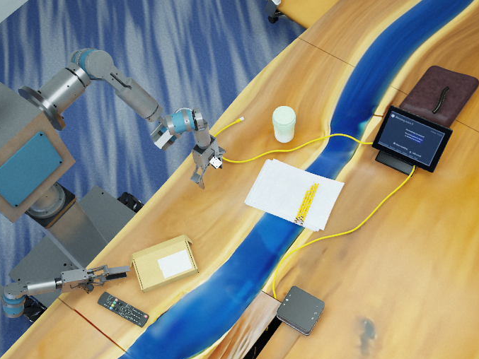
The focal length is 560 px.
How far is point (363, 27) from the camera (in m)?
2.523
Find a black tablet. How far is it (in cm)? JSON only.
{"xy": [403, 147], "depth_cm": 213.6}
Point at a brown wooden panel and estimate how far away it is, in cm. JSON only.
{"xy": [222, 354], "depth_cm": 187.8}
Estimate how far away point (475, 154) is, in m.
2.205
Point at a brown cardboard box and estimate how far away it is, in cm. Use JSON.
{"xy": [175, 261], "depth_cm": 200.1}
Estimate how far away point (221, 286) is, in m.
1.999
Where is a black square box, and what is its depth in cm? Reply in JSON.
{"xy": [297, 314], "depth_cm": 187.0}
